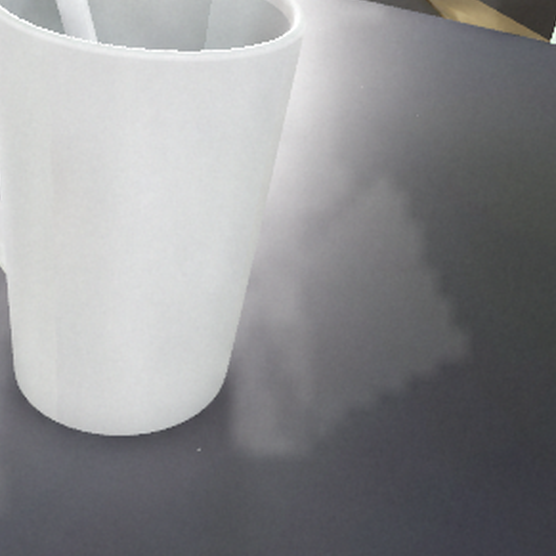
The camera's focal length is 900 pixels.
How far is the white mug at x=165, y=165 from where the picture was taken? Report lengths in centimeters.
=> 22.1
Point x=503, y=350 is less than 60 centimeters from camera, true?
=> Yes
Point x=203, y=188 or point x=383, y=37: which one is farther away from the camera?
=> point x=383, y=37
